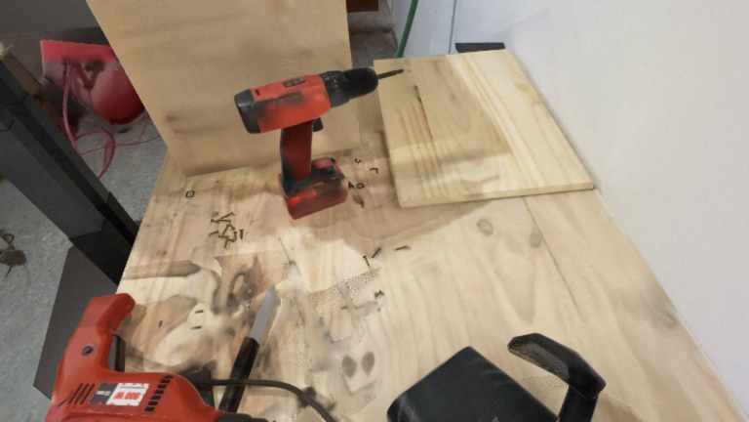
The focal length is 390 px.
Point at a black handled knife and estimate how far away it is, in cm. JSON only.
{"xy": [261, 318], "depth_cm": 54.9}
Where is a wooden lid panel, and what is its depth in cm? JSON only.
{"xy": [462, 134], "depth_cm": 77.7}
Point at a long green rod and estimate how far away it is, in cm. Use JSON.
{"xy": [405, 31], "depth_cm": 141.6}
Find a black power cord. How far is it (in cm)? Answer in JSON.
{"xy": [313, 403], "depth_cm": 44.6}
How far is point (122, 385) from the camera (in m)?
0.45
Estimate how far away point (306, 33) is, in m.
0.60
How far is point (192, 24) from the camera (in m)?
0.56
